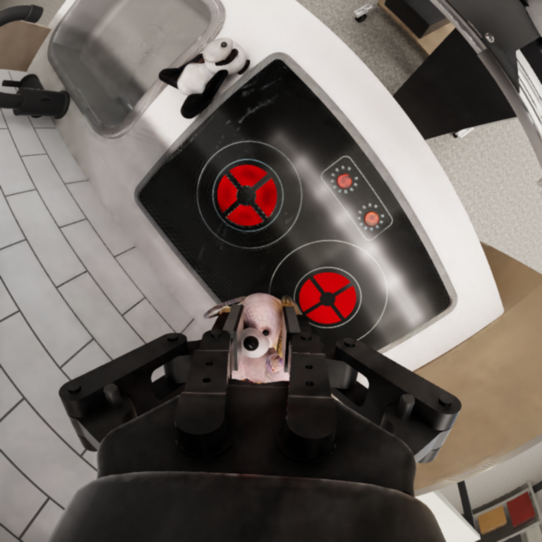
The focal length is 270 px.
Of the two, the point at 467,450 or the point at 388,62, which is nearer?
the point at 467,450

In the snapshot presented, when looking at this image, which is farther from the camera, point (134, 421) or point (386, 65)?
point (386, 65)

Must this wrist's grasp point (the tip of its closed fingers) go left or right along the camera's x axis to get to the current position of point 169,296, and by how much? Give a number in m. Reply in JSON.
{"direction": "left", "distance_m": 0.100}

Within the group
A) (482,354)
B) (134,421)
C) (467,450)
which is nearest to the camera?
(134,421)

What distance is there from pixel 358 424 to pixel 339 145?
0.626 ft

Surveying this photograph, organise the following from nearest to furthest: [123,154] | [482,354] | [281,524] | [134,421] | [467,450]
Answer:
[281,524] < [134,421] < [467,450] < [482,354] < [123,154]

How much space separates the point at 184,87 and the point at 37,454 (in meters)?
0.274

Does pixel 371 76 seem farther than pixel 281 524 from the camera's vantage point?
Yes

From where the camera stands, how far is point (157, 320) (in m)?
0.237

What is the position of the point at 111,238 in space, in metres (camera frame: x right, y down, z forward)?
(-0.160, -0.033, 0.241)

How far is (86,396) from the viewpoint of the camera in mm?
64

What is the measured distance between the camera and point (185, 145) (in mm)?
213

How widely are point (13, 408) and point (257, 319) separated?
16.1cm

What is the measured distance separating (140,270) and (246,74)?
8.16 inches

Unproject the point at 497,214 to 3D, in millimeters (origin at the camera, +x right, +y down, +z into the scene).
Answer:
(821, -206, 735)

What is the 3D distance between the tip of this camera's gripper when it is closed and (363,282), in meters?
0.114

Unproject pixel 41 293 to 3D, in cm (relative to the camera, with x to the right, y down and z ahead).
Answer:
(-16.8, 1.7, 15.0)

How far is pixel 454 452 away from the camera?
145mm

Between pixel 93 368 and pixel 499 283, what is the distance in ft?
1.357

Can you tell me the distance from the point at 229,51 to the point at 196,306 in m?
0.234

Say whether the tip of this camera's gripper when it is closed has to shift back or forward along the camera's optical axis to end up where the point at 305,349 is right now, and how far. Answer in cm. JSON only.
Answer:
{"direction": "back", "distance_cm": 4.8}

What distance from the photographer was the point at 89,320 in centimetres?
17.7

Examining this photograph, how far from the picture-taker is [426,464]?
15.4 cm

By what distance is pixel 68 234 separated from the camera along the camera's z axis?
0.646 feet

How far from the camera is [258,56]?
17.9 cm

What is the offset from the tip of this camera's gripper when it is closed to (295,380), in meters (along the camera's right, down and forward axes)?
(0.012, 0.001, -0.076)

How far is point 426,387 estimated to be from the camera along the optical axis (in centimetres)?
7.6
